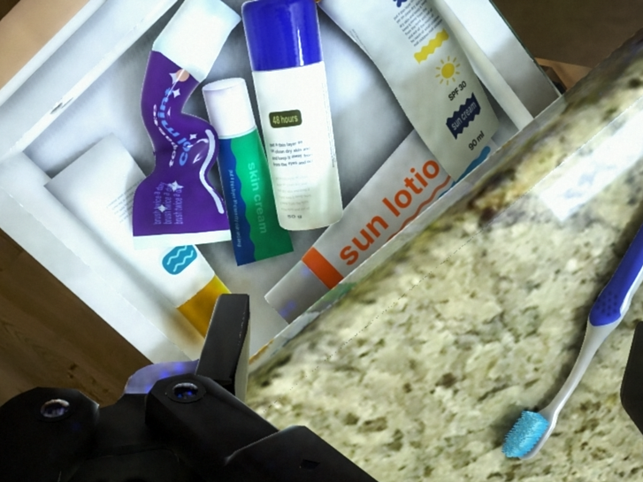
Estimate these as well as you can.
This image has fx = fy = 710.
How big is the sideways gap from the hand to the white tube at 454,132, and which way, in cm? right: 4.7 centimeters
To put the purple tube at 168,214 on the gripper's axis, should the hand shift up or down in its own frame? down
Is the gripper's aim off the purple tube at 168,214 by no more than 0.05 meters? no
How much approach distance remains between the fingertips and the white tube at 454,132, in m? about 0.230 meters
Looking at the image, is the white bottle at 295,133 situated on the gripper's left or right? left
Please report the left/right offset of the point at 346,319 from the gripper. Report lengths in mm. left: 16 millimeters
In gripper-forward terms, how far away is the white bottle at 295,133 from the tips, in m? about 0.203 meters
